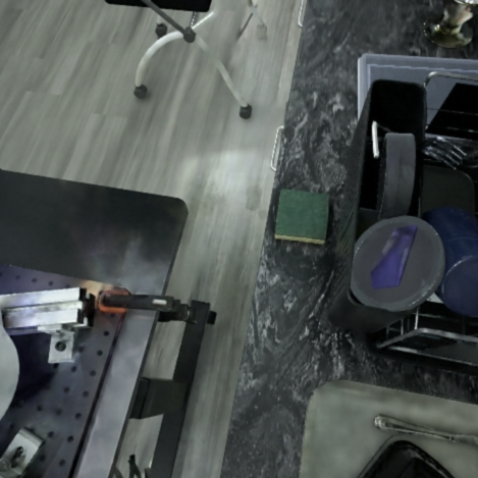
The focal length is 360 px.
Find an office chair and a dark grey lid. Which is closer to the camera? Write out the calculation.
Office chair: pixel (168, 4), depth ~ 127.7 cm
Dark grey lid: pixel (402, 191), depth ~ 31.0 cm
Depths: 31.0 < 127.7
Answer: dark grey lid
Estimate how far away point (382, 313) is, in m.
0.310
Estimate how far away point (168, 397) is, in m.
0.928
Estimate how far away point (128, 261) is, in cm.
52.8
